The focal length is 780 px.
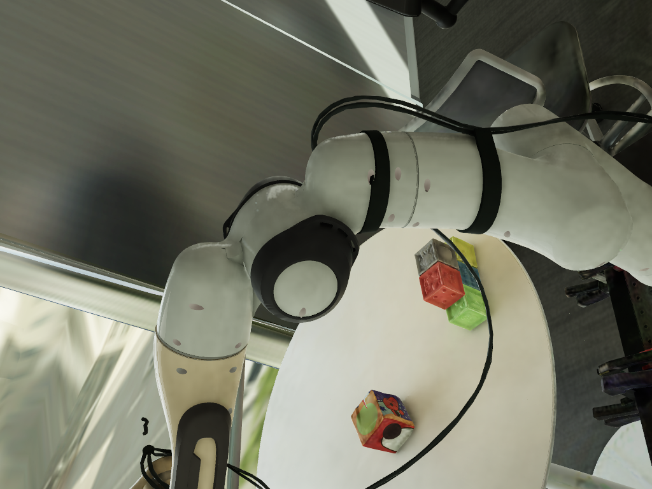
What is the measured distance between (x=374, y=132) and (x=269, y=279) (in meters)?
0.202

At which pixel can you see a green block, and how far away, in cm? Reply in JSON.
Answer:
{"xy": [472, 312], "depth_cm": 140.3}

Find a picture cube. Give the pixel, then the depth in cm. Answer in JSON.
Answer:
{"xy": [380, 413], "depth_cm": 145.2}

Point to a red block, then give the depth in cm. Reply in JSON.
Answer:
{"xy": [440, 276], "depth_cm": 138.9}

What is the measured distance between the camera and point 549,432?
121.6 cm

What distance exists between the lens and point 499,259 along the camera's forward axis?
56.74 inches

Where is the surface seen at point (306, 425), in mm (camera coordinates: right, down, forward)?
(-45, 415, 1793)

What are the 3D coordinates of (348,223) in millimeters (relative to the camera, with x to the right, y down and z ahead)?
(25, -23, 848)

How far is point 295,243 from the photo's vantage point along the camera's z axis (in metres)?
0.801

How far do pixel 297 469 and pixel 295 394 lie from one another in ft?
0.614

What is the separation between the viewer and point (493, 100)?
1.954 meters

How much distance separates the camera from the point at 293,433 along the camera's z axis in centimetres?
183.0

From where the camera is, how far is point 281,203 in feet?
2.854

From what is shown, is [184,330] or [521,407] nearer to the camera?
[184,330]

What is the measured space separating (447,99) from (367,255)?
0.436m

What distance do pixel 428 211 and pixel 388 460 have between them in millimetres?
797

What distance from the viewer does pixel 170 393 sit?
89.6cm

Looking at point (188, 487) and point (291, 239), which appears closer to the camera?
point (291, 239)

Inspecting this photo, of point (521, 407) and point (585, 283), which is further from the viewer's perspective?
point (585, 283)

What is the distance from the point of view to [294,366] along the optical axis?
6.323 feet
